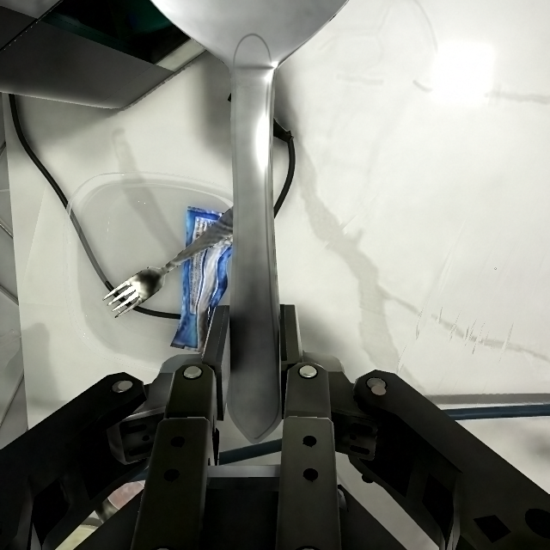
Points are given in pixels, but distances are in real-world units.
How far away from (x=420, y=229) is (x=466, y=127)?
82 mm

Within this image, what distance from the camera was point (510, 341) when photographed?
392mm

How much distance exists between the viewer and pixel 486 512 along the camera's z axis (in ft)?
0.306

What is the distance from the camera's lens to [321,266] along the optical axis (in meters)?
0.408

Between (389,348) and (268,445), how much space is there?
14.2 centimetres

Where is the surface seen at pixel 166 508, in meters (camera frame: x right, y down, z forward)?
(-0.021, 0.044, 0.090)

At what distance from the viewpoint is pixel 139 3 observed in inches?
12.90

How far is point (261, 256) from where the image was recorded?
15.5 cm

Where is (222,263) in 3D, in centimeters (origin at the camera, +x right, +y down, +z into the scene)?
(-4.5, -1.0, 40.7)

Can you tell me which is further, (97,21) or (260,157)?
(97,21)

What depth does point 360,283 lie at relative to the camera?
40.5 centimetres

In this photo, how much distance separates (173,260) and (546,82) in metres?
0.315

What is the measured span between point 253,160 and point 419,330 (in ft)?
0.988

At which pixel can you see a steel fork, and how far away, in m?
(143,280), 0.437 m

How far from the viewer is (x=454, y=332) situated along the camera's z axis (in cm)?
39.9

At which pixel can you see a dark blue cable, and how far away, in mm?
(524, 408), 357 mm

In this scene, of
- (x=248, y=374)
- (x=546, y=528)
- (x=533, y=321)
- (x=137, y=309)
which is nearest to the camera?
(x=546, y=528)

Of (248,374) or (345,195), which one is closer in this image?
(248,374)

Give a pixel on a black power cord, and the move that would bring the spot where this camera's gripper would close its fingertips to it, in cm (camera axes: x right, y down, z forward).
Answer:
(60, 194), offset (-18.8, -9.3, 25.5)

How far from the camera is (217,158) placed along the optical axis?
40.2 centimetres
